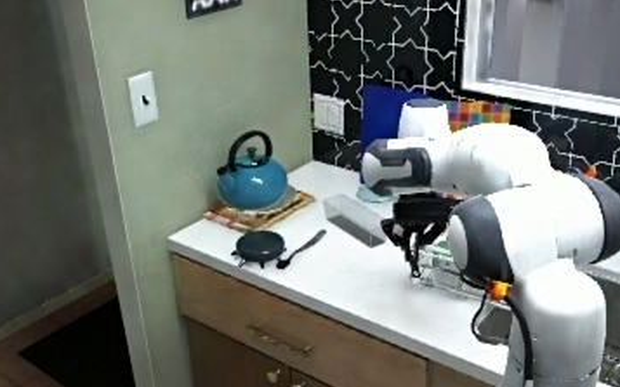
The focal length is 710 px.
depth reading for the black round kitchenware located at (254, 242) (m) = 1.9
distance camera to the blue kettle located at (268, 181) (m) = 2.0
the clear rectangular container located at (351, 224) camera depth (m) = 1.9
